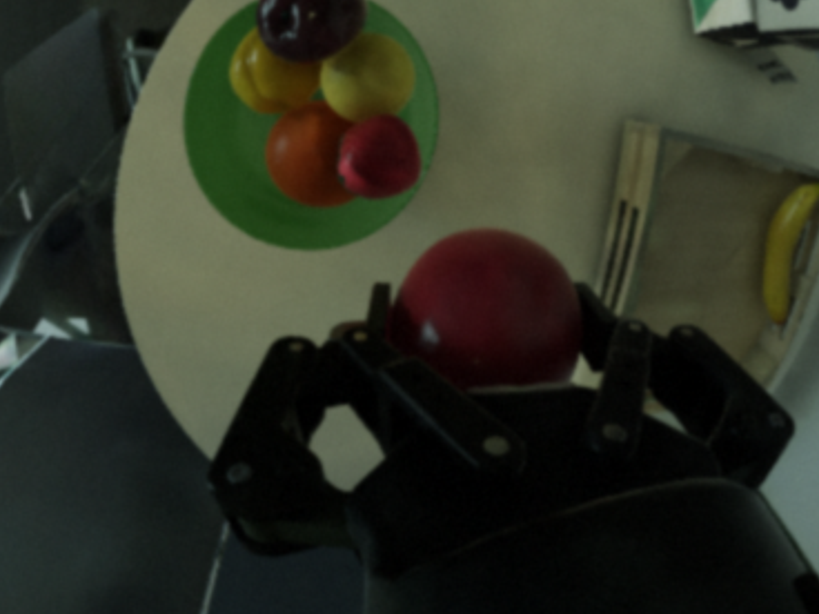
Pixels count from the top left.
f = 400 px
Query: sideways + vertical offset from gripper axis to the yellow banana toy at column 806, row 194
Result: 0.376 m to the right, 0.037 m up.
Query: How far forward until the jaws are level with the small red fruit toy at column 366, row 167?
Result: 0.043 m.
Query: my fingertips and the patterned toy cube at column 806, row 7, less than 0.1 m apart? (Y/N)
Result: N.
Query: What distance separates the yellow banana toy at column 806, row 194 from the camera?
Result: 0.282 m.
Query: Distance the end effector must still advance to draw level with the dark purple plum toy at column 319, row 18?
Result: 0.021 m.
